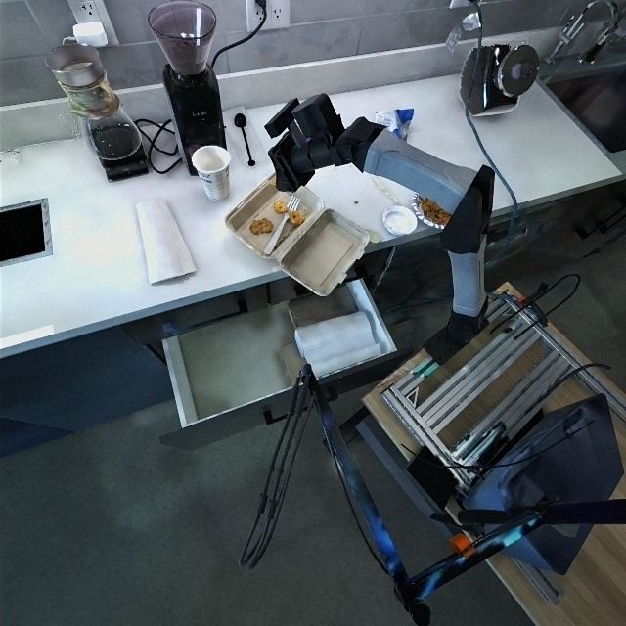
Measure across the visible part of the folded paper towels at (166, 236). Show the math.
Actual span ≈ 8.9 cm
Edges: (143, 242), (180, 233)
Span in the image = √((180 - 143)² + (242 - 233)²) = 38 px
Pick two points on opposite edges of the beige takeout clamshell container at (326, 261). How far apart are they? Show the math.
Actual span ≈ 31.8 cm
Edges: (247, 193), (348, 269)
Span in the image = √((348 - 247)² + (269 - 193)²) = 126 px
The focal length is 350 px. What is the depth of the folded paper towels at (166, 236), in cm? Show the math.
Depth = focal length · actual span / span in the image = 350 · 8.9 / 38 = 82.0 cm
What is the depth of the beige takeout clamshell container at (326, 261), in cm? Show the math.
Depth = focal length · actual span / span in the image = 350 · 31.8 / 126 = 88.3 cm
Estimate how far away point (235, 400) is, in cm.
115.6
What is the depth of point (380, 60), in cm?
111.6
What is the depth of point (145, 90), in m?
0.94
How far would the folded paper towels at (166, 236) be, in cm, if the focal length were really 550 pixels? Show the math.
Depth = focal length · actual span / span in the image = 550 · 8.9 / 38 = 128.8 cm
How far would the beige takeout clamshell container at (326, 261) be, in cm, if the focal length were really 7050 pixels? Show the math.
Depth = focal length · actual span / span in the image = 7050 · 31.8 / 126 = 1779.3 cm
